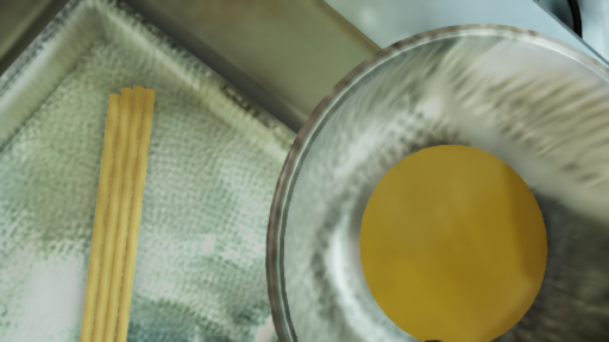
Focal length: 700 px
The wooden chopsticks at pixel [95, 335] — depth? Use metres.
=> 0.380 metres
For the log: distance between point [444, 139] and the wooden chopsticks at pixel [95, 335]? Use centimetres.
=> 24.7 centimetres
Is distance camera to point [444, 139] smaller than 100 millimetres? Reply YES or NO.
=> NO
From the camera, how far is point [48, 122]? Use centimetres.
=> 40.2 centimetres
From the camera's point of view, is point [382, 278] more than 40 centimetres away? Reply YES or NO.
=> NO
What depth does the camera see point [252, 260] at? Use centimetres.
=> 40.6 centimetres
